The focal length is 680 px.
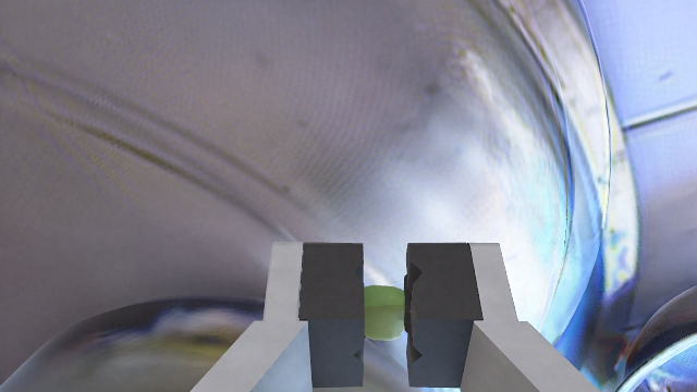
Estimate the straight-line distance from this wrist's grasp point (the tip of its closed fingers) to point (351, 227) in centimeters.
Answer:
13.5

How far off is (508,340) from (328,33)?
0.451ft

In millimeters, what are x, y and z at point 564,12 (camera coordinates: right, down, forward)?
(80, -68, 251)

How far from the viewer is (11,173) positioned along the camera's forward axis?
222mm

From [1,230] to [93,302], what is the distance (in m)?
0.045

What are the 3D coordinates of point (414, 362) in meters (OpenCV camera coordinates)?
(0.010, 0.025, 0.103)

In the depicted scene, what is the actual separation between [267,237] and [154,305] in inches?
1.83

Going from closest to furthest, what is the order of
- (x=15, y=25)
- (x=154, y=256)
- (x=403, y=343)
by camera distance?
(x=15, y=25) → (x=154, y=256) → (x=403, y=343)

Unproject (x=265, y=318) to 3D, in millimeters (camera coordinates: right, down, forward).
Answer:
(-12, 17, 96)

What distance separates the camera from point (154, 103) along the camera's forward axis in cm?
21.1

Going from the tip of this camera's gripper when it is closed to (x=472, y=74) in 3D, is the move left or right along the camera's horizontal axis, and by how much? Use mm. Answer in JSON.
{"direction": "right", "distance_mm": 36}

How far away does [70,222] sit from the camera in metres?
0.236

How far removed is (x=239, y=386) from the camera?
8.7cm

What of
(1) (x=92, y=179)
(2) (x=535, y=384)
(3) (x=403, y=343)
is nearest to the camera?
(2) (x=535, y=384)

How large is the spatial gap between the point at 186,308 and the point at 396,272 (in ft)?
0.272

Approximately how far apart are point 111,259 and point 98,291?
0.066 ft

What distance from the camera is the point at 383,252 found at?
26.1 centimetres

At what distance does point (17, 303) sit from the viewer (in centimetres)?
26.6

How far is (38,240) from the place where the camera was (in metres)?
0.242

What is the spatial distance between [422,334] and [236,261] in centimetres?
16.1

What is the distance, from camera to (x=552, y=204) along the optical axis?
284 millimetres

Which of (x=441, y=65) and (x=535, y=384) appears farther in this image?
(x=441, y=65)

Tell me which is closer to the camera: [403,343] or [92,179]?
[92,179]

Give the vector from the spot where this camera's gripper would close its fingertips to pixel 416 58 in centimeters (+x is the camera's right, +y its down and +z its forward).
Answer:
(1.6, -5.6, 10.3)

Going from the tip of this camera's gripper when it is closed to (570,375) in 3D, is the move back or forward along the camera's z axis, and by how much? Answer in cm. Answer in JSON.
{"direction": "back", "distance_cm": 2.8}

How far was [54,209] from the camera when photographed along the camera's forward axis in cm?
23.2

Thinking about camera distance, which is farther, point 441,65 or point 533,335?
point 441,65
